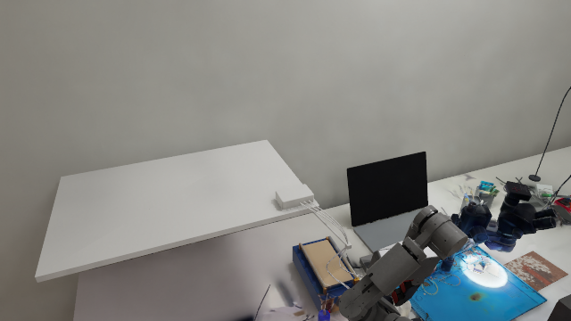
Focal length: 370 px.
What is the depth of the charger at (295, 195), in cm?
118.2
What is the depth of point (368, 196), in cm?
173.8
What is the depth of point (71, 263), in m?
0.969
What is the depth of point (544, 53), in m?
2.006
